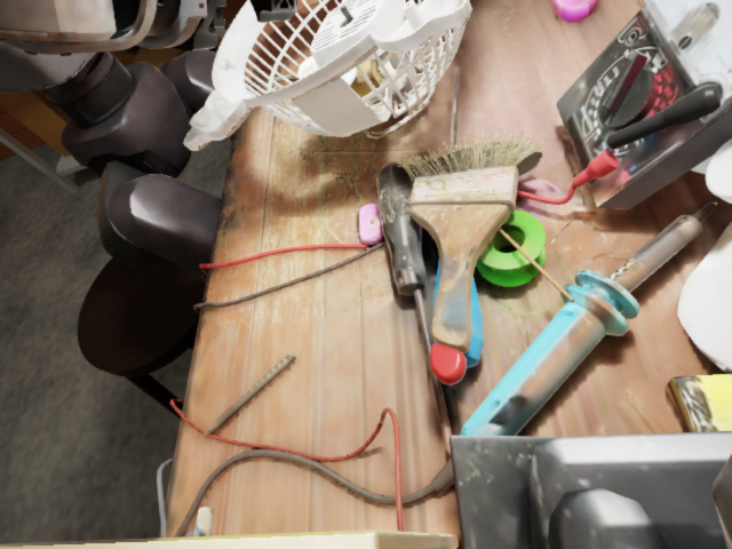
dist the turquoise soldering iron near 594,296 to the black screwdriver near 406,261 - 12 centimetres
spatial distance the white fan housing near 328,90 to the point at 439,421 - 23 centimetres
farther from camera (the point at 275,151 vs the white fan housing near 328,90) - the point at 275,151
